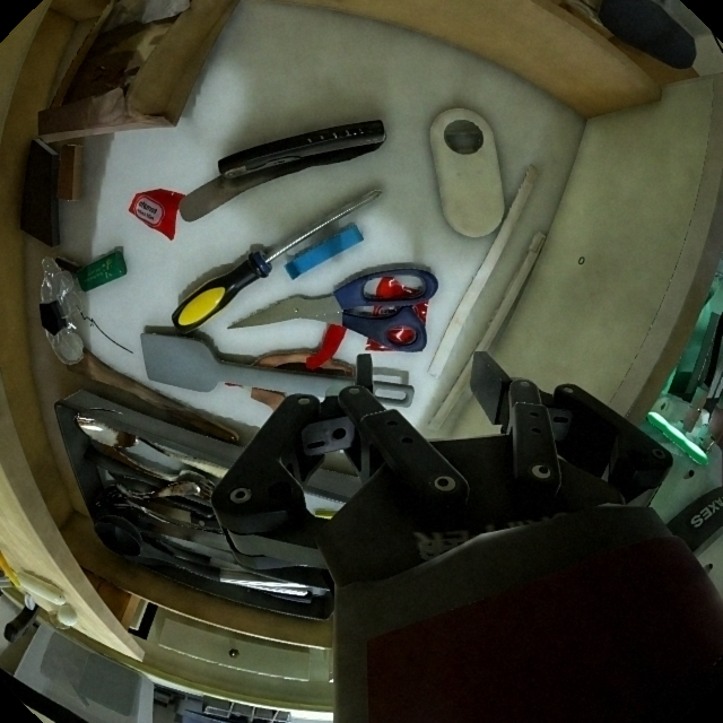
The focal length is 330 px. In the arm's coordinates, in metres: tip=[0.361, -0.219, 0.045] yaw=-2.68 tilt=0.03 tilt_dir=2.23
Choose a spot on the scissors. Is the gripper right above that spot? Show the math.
Scissors: at (320, 312)
Where the gripper would land: (399, 312)
Gap right in the image: about -0.062 m
Gap up in the image: about 0.001 m
Image right, in the arm's axes = (cos(yaw), sin(yaw)) = (cos(-2.68), sin(-2.68)) = (-0.895, -0.445)
Image up, in the arm's axes = (-sin(yaw), cos(yaw)) = (0.445, -0.895)
Move = gap right * image right + gap up * image up = -0.062 * (-0.895, -0.445) + 0.001 * (0.445, -0.895) = (0.056, 0.027) m
Goal = tip + move = (0.361, -0.219) + (0.056, 0.027) = (0.417, -0.192) m
Distance to move = sqrt(0.056^2 + 0.027^2) = 0.062 m
Lined up (within 0.02 m)? 0.062 >= 0.02, so no
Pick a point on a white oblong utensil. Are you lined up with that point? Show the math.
White oblong utensil: at (462, 192)
Where the gripper would land: (399, 312)
Gap right in the image: about 0.049 m
Gap up in the image: about 0.095 m
Image right, in the arm's axes = (cos(yaw), sin(yaw)) = (cos(-2.68), sin(-2.68)) = (-0.895, -0.445)
Image up, in the arm's axes = (-sin(yaw), cos(yaw)) = (0.445, -0.895)
Move = gap right * image right + gap up * image up = 0.049 * (-0.895, -0.445) + 0.095 * (0.445, -0.895) = (-0.002, -0.107) m
Goal = tip + move = (0.361, -0.219) + (-0.002, -0.107) = (0.359, -0.326) m
Distance to move = sqrt((-0.002)^2 + (-0.107)^2) = 0.107 m
Lined up (within 0.02 m)? 0.107 >= 0.02, so no
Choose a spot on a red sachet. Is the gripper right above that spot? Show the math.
Red sachet: at (389, 288)
Where the gripper would land: (399, 312)
Gap right in the image: about -0.007 m
Gap up in the image: about 0.018 m
Image right, in the arm's axes = (cos(yaw), sin(yaw)) = (cos(-2.68), sin(-2.68)) = (-0.895, -0.445)
Image up, in the arm's axes = (-sin(yaw), cos(yaw)) = (0.445, -0.895)
Move = gap right * image right + gap up * image up = -0.007 * (-0.895, -0.445) + 0.018 * (0.445, -0.895) = (0.014, -0.013) m
Goal = tip + move = (0.361, -0.219) + (0.014, -0.013) = (0.375, -0.232) m
Distance to move = sqrt(0.014^2 + (-0.013)^2) = 0.019 m
Lined up (within 0.02 m)? 0.019 < 0.02, so yes
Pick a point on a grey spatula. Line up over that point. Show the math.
Grey spatula: at (171, 354)
Where the gripper would land: (399, 312)
Gap right in the image: about -0.204 m
Gap up in the image: about -0.028 m
Image right, in the arm's axes = (cos(yaw), sin(yaw)) = (cos(-2.68), sin(-2.68)) = (-0.895, -0.445)
Image up, in the arm's axes = (-sin(yaw), cos(yaw)) = (0.445, -0.895)
Move = gap right * image right + gap up * image up = -0.204 * (-0.895, -0.445) + (-0.028) * (0.445, -0.895) = (0.170, 0.116) m
Goal = tip + move = (0.361, -0.219) + (0.170, 0.116) = (0.531, -0.103) m
Distance to move = sqrt(0.170^2 + 0.116^2) = 0.206 m
Lined up before moving (within 0.02 m)? 0.206 >= 0.02, so no
